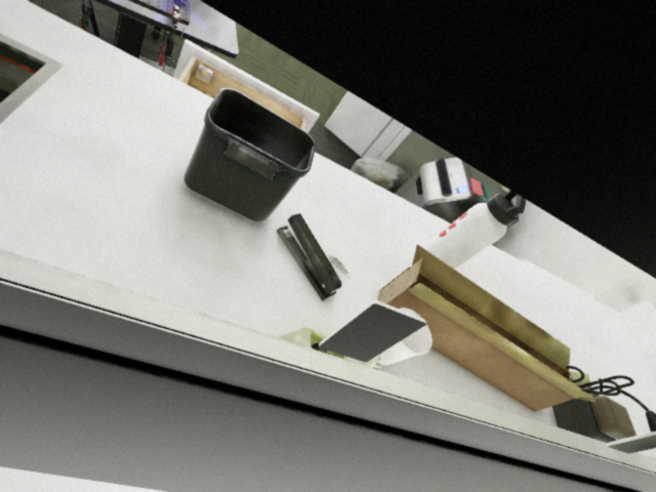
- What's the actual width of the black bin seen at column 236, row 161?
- I'd estimate 171 millimeters.
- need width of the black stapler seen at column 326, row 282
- Approximately 55 millimeters.
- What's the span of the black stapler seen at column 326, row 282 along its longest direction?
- 170 millimeters end to end.
